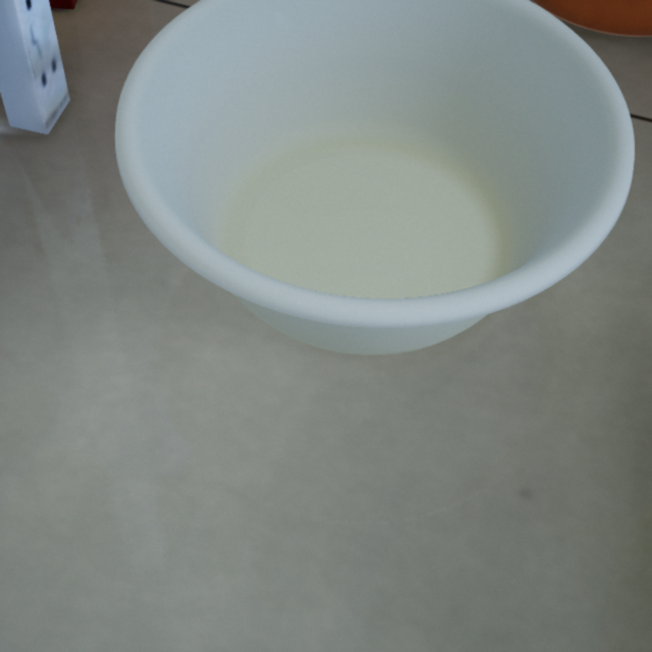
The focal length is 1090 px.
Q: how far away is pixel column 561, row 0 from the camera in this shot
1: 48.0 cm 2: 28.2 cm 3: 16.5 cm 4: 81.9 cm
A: 4
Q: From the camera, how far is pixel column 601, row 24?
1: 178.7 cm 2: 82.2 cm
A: 2
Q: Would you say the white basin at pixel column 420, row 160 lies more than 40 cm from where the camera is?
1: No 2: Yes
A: 2
